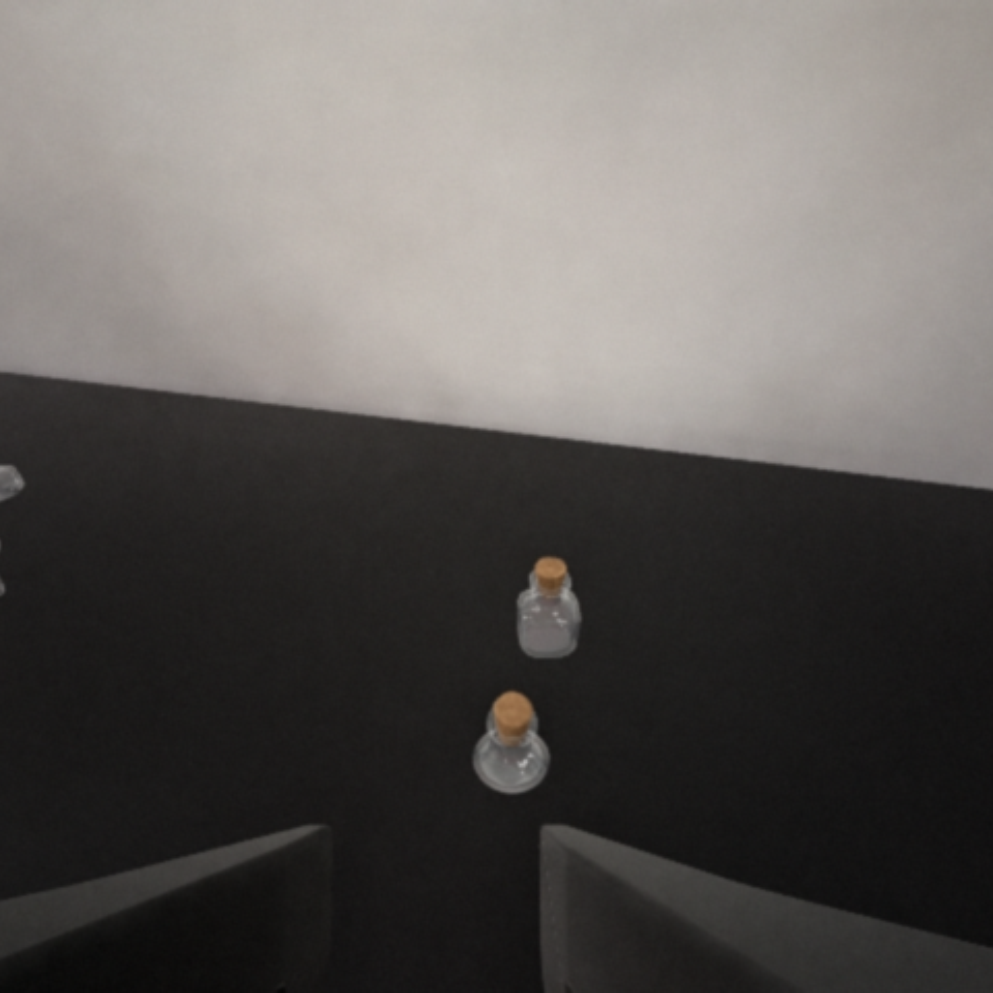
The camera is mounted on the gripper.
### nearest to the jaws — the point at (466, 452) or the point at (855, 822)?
point at (855, 822)

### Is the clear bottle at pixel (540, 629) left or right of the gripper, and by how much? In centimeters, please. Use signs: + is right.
2.3

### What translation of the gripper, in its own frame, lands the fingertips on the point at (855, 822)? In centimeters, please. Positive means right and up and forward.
[8.4, -2.2, 5.8]

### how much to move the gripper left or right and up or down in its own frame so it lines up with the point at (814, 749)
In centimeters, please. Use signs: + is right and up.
[8.4, -1.2]

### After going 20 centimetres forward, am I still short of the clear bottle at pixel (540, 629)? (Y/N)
N

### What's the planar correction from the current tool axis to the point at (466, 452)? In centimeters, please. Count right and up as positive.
[0.4, 7.4]

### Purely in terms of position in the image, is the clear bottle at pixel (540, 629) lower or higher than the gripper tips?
higher

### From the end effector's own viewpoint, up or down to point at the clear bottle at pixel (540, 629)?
up

